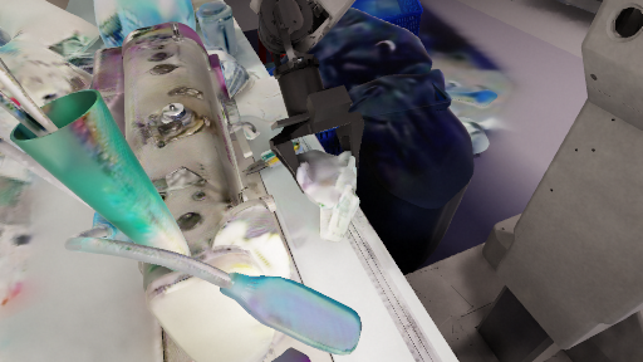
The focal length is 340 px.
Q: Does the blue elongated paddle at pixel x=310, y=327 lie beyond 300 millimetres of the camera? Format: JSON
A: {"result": false}
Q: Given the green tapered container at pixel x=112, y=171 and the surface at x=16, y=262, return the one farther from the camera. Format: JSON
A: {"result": "surface at x=16, y=262"}
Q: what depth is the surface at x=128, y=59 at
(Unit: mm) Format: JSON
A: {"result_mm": 460}
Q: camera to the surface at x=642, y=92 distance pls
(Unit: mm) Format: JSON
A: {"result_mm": 321}
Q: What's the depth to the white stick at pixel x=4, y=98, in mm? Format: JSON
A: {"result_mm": 147}
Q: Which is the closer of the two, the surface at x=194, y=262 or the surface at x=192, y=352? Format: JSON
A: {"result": "surface at x=194, y=262"}
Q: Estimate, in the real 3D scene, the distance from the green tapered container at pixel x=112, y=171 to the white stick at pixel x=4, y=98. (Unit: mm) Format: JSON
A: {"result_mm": 51}
